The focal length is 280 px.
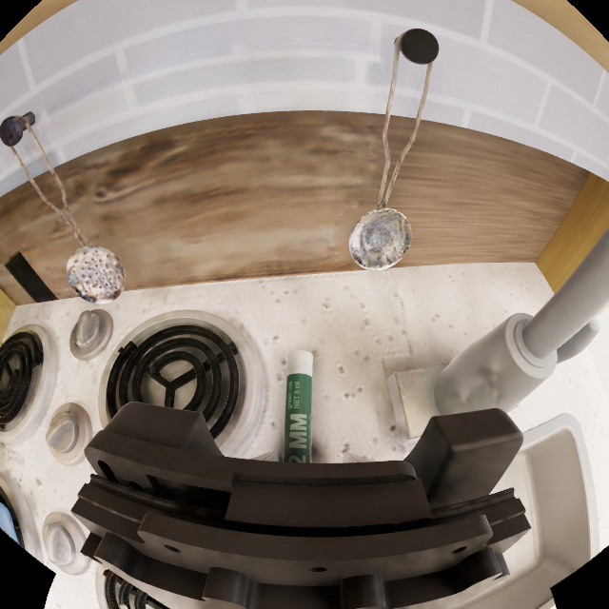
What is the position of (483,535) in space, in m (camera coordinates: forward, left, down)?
(0.022, -0.024, 0.031)

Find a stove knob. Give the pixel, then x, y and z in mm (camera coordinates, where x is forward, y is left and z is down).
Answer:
[66,422], at (140, 179, 89)

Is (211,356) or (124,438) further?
(211,356)

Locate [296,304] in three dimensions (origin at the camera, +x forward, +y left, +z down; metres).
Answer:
(0.224, 0.007, 0.000)

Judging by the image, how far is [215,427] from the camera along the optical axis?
14.8 cm

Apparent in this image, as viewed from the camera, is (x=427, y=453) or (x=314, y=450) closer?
(x=427, y=453)

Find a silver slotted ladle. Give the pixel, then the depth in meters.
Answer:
(107, 274), 0.161 meters

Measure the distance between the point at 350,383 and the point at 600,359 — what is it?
1.547m

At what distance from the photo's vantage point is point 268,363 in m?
0.194

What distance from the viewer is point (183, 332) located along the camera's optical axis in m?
0.190

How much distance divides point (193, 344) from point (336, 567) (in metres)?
0.178

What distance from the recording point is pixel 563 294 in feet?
0.240

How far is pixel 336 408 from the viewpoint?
0.571ft

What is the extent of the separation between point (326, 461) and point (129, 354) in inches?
6.36

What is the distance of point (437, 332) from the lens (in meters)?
0.207

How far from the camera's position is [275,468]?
37mm

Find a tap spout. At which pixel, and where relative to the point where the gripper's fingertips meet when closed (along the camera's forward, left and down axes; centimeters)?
(548,322), offset (-6.2, -9.6, -8.1)

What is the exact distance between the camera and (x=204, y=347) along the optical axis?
18.0 cm

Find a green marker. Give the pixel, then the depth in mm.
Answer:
[302, 368], 173 mm

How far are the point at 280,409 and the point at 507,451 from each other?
5.94 inches
